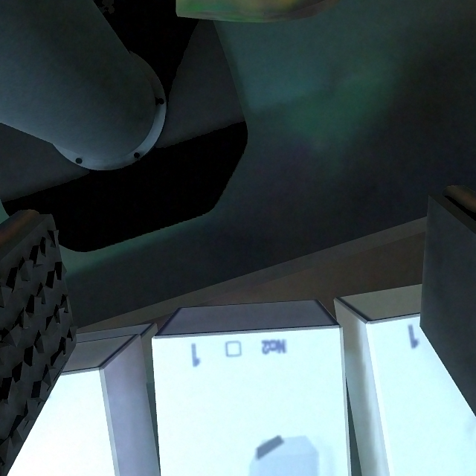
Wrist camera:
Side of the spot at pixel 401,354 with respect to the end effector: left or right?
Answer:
right
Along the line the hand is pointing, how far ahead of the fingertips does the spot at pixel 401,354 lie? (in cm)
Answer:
~2.4 centimetres
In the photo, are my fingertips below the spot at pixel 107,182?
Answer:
yes
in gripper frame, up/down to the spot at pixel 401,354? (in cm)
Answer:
down by 3.2 centimetres
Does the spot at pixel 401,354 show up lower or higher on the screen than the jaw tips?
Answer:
lower
